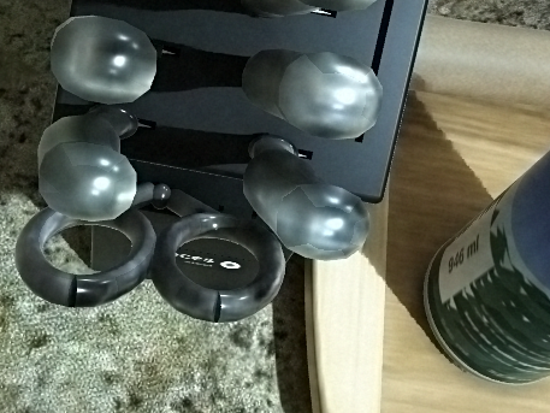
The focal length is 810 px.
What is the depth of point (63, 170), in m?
0.18
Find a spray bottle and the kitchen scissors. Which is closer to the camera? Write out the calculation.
Spray bottle: pixel (525, 277), depth ~ 33.6 cm
Kitchen scissors: pixel (137, 264), depth ~ 25.4 cm
Comparison: 25.4 < 33.6
Closer to the camera: kitchen scissors
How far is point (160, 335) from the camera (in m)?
0.43
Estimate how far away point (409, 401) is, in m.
0.41
